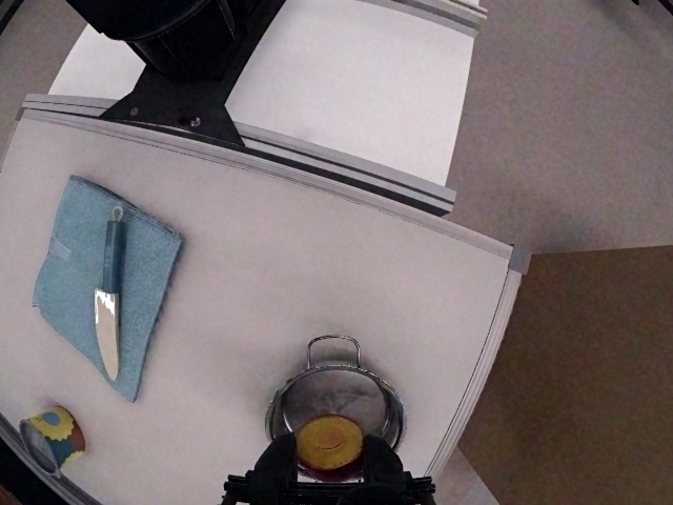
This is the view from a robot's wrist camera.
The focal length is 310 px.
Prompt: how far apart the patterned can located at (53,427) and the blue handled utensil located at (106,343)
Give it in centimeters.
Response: about 13.7 centimetres

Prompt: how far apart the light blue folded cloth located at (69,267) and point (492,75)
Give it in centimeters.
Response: about 137.1 centimetres

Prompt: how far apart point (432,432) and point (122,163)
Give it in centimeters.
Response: about 35.5 centimetres

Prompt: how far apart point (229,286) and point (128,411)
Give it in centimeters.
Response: about 16.9 centimetres

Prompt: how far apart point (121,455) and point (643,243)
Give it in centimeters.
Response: about 186.0 centimetres

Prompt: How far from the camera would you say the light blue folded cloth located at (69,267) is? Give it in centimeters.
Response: about 21.0 centimetres

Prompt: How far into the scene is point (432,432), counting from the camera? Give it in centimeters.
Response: about 21.4 centimetres

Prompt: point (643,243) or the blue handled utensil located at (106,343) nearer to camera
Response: the blue handled utensil located at (106,343)

